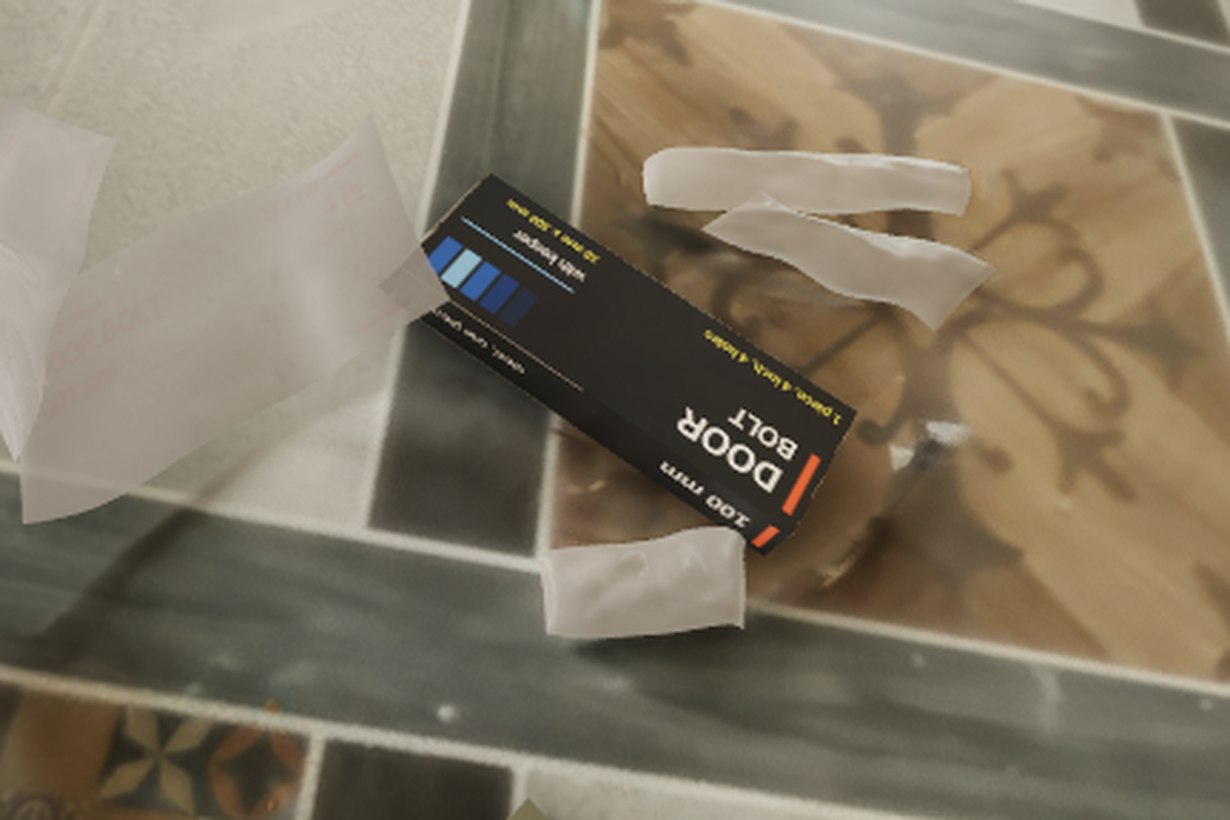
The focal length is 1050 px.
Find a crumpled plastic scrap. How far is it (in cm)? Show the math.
Pixel: (579, 593)
Opposite edges: (544, 591), (743, 576)
Size in the image = √((743 − 544)² + (591 − 576)²) = 200 px
Actual size ≈ 5.5 cm
Depth = focal length × actual size / size in the image = 1050 × 5.5 / 200 = 28.9 cm
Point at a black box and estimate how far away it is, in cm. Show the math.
Pixel: (755, 422)
Opposite edges: (430, 230), (816, 488)
Size in the image = √((816 − 430)² + (488 − 230)²) = 464 px
Actual size ≈ 13.4 cm
Depth = focal length × actual size / size in the image = 1050 × 13.4 / 464 = 30.3 cm
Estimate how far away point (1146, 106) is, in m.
0.439
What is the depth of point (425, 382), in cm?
30.9
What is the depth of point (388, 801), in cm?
24.9
